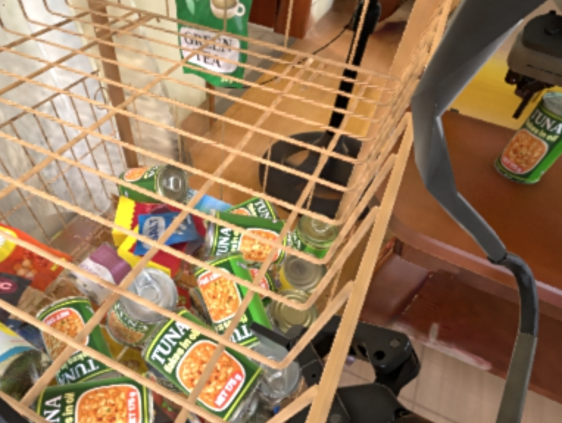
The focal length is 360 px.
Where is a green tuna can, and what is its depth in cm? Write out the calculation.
Position in the image: (524, 156)
Edge pixels: (525, 120), (561, 153)
Apparent size = √((561 − 525)² + (153 − 120)²) = 49 px
Actual size ≈ 5.3 cm
Distance = focal length × actual size / apparent size = 360 × 5.3 / 49 = 38.9 cm
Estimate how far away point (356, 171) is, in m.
0.40
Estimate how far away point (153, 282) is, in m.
0.34
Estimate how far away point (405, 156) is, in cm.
12.7
